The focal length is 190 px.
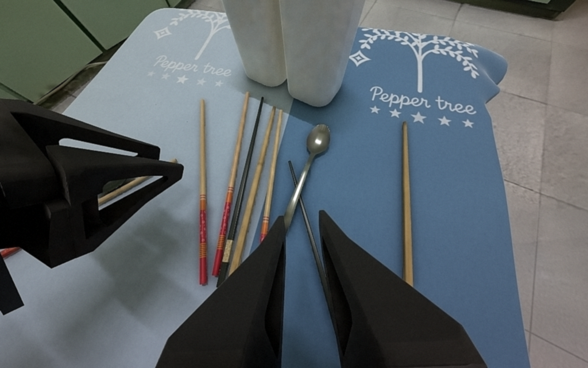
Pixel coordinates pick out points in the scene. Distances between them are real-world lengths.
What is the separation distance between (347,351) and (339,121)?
0.23 metres

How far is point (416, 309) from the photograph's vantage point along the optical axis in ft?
0.14

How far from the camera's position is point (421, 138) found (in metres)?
0.23

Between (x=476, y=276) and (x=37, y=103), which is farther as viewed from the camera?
(x=37, y=103)

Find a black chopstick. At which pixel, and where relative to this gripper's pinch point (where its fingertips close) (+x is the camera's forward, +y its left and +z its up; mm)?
(317, 263), offset (63, -18, -53)

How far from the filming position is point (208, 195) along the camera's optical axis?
0.21 meters

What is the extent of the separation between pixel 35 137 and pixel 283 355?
0.23 meters

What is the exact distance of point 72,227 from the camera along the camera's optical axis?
0.10m

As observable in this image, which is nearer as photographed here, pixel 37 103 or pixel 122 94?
pixel 122 94

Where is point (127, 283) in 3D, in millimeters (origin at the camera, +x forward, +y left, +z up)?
(183, 162, -96)

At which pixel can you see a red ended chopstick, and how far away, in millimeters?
(202, 279), 176 millimeters

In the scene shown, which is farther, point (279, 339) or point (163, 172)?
point (163, 172)

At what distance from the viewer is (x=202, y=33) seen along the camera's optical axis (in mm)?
329

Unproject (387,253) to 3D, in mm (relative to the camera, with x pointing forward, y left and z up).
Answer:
(185, -92, -68)

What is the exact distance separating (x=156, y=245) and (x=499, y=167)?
0.39 m

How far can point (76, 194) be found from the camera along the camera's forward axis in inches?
3.62

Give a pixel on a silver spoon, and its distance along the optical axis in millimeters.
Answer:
(321, 134), 233 millimeters

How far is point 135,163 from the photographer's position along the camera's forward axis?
119 millimetres

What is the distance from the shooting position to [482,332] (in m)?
0.16

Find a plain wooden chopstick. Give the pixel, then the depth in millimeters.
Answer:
(405, 200), 197 millimeters

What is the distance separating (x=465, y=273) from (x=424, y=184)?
0.298 feet
